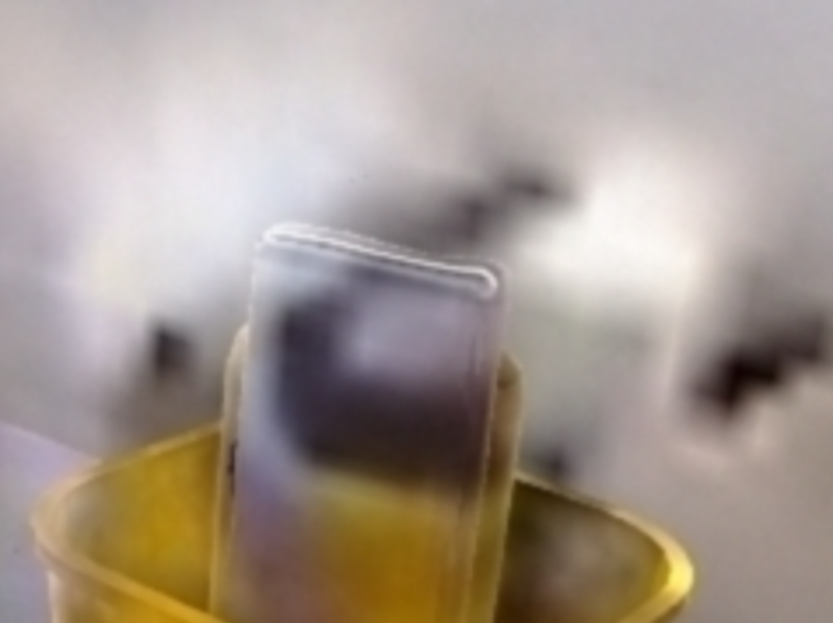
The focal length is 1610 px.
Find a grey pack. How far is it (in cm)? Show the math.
Pixel: (386, 484)
Opposite edges: (238, 441), (486, 476)
Size in the image = √((486 - 238)² + (476 - 441)²) = 250 px
Physical size ≈ 7.1 cm
Depth = focal length × physical size / size in the image = 1610 × 7.1 / 250 = 45.7 cm
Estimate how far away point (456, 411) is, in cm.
41.9
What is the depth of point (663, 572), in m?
0.495
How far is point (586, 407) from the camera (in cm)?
64.7
